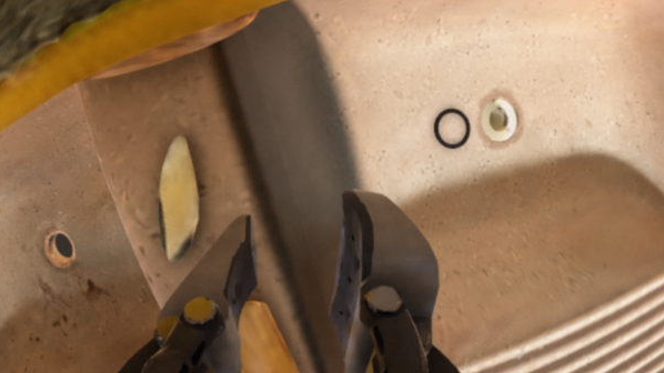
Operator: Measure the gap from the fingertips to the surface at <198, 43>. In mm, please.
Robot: 74 millimeters
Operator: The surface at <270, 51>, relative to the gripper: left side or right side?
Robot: Left
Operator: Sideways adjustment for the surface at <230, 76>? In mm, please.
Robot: Left: 30 millimeters
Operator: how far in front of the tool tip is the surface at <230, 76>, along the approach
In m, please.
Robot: 0.058 meters
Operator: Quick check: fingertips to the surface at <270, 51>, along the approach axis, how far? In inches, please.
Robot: 5.6 inches
